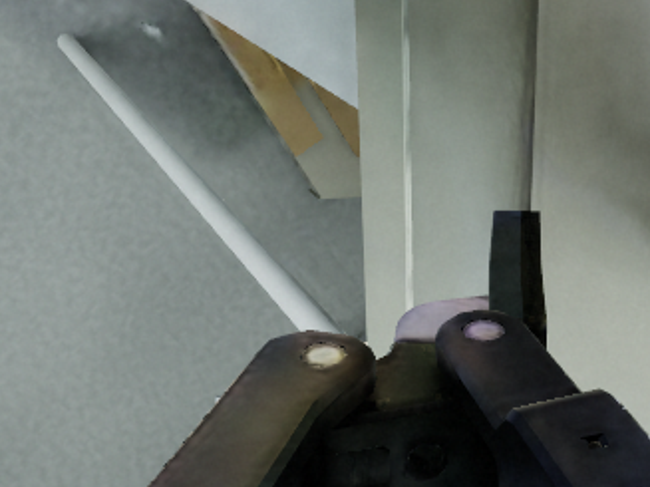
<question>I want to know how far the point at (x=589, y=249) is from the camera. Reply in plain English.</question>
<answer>Looks like 10.0 inches.</answer>
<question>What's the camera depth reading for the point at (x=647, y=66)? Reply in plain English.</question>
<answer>About 8.6 inches from the camera.</answer>
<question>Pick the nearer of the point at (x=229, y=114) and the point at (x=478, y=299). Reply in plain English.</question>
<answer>Pretty sure it's the point at (x=478, y=299).</answer>
